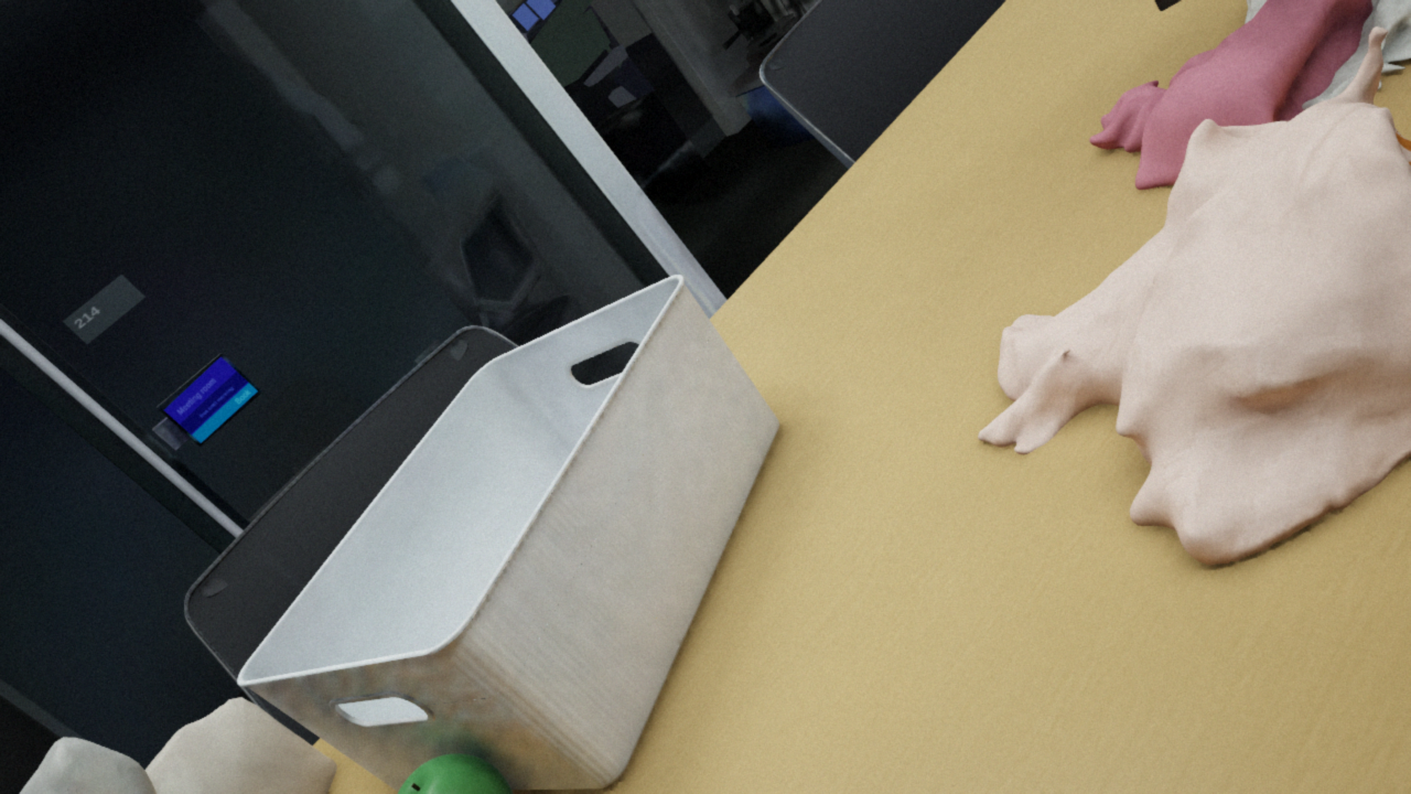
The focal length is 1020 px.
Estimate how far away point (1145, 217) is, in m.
0.78
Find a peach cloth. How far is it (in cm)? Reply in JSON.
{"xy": [1218, 332], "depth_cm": 50.5}
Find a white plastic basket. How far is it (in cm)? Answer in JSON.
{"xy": [535, 505], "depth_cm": 100.8}
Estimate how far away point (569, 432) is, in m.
1.02
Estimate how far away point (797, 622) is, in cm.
67.2
